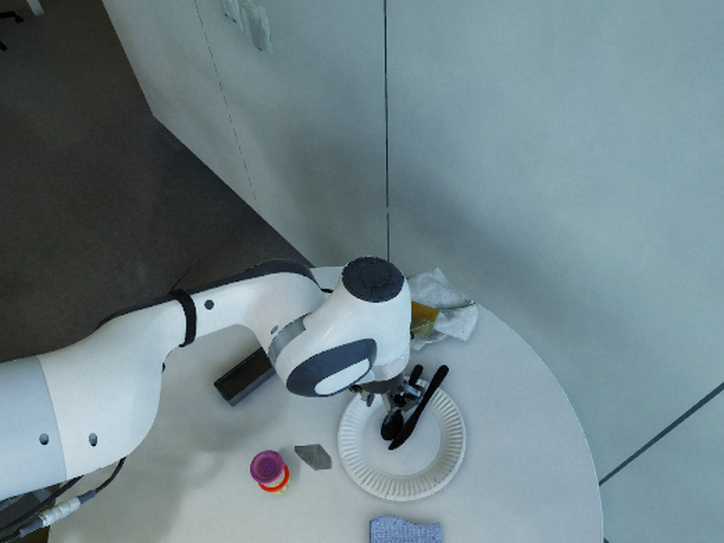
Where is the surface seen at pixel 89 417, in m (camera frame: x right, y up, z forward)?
(-0.217, -0.118, 0.424)

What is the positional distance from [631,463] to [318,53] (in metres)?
1.417

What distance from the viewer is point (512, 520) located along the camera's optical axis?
81.0cm

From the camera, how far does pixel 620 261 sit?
3.302 ft

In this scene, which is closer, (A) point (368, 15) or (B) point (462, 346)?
(B) point (462, 346)

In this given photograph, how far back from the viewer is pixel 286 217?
8.015 ft

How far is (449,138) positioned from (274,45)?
0.725 metres

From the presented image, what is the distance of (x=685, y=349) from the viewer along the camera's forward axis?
39.00 inches

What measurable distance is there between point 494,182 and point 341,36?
0.543 m

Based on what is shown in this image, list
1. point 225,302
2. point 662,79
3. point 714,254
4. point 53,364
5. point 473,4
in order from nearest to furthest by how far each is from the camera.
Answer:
point 53,364 → point 225,302 → point 662,79 → point 714,254 → point 473,4

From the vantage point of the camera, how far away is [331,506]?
841 millimetres

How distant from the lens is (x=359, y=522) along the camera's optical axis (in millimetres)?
822

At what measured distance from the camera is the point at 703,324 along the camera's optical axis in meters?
0.925

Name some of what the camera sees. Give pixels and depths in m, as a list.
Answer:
- plate (438, 433): 0.904 m
- black block (245, 381): 0.958 m

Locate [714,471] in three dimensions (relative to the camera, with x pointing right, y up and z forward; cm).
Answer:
(81.4, -46.1, 110.9)

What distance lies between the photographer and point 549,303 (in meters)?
1.257

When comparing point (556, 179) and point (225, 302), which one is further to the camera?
point (556, 179)

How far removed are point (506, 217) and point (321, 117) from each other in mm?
728
